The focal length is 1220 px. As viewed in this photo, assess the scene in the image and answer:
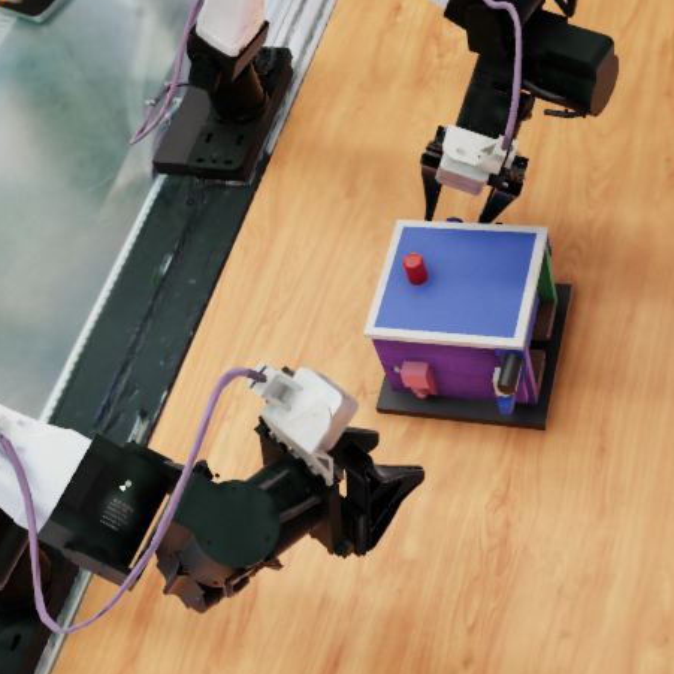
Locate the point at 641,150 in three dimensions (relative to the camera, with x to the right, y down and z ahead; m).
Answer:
(0.324, -0.199, 1.291)

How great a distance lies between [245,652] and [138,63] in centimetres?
82.9

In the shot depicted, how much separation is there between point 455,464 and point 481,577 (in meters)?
0.115

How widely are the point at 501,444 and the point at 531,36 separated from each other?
0.369 metres

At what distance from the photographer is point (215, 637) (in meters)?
1.093

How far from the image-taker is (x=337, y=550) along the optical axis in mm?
889

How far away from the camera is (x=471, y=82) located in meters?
1.096

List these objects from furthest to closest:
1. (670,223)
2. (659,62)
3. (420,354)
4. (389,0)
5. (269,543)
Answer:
1. (389,0)
2. (659,62)
3. (670,223)
4. (420,354)
5. (269,543)

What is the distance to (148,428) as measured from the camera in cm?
124.8

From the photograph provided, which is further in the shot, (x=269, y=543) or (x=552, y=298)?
(x=552, y=298)

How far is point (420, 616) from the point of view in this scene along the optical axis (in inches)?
41.58

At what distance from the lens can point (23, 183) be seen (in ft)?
4.938

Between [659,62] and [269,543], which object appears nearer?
[269,543]

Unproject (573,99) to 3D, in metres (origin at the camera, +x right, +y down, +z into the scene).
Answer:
(0.205, -0.206, 1.051)

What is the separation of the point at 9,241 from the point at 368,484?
75.8 cm

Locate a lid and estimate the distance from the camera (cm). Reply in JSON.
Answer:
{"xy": [483, 272], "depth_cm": 110.1}

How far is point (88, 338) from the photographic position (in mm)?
1332

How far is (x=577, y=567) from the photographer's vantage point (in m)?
1.046
